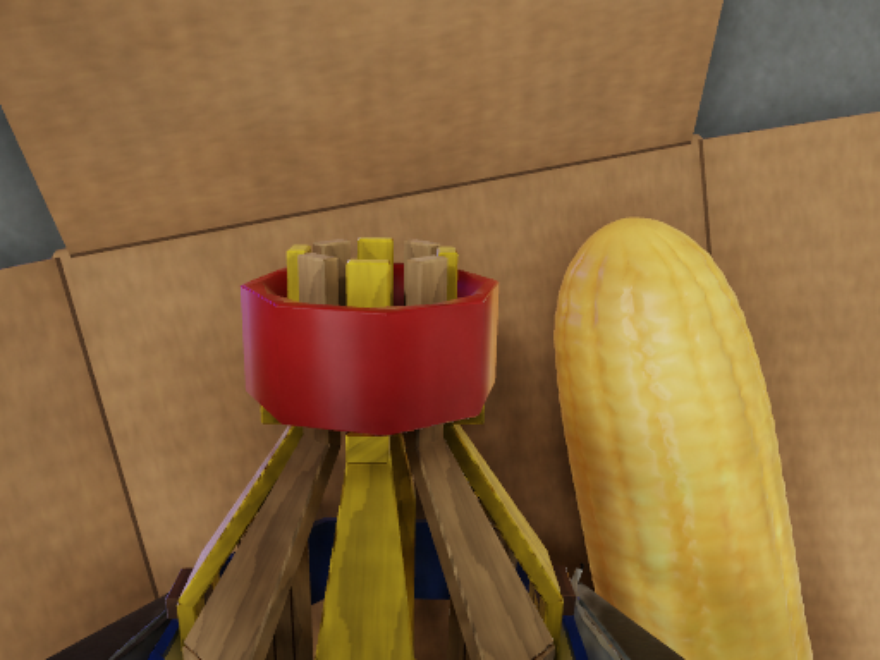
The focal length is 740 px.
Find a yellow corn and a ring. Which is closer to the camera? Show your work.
Yellow corn: pixel (629, 346), depth: about 12.5 cm
Ring: pixel (456, 360), depth: about 9.0 cm
Compare the depths: 9.0 < 12.5
Closer: ring
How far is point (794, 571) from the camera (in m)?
0.137
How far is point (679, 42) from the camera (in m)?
0.137
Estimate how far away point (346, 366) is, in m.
0.086
